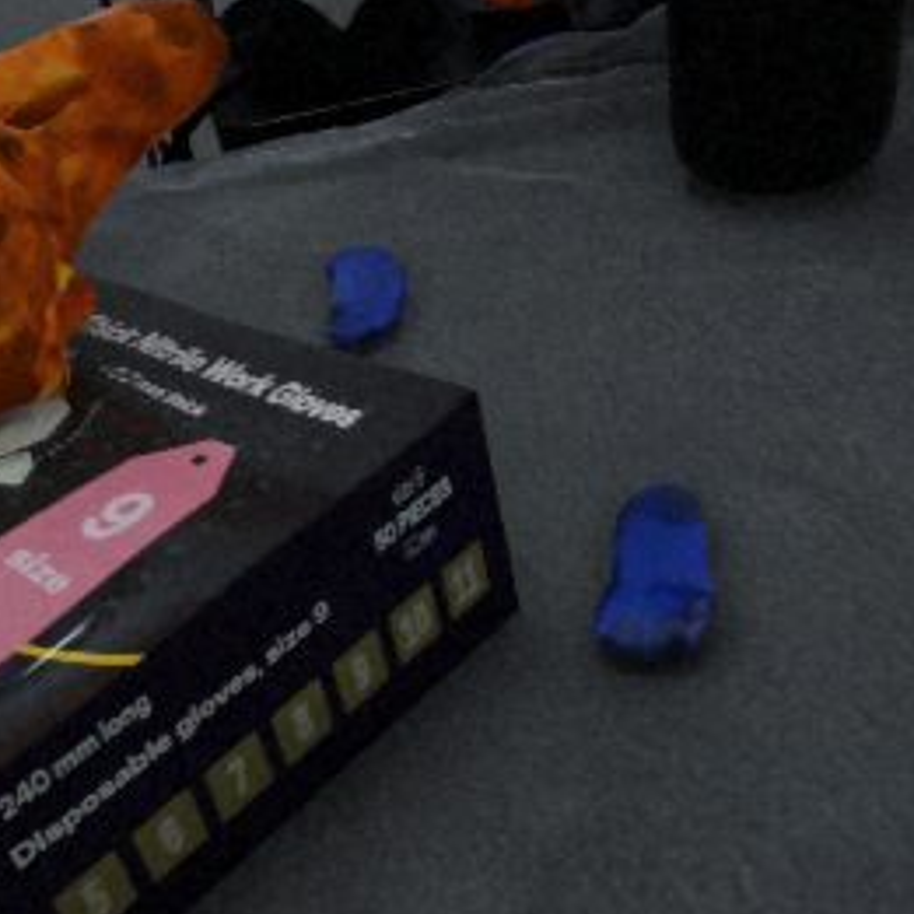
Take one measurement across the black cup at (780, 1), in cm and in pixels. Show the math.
True size: about 7.9 cm
Opposite edges: (665, 1), (909, 1)
Apparent size = 909 - 665 = 244 px
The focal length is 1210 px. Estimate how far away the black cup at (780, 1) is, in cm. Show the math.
Depth = focal length * true size / apparent size = 1210 * 7.9 / 244 = 39.2 cm
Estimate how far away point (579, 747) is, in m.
0.246
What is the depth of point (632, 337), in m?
0.370
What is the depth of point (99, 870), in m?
0.206
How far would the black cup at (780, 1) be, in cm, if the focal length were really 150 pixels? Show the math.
Depth = focal length * true size / apparent size = 150 * 7.9 / 244 = 4.9 cm
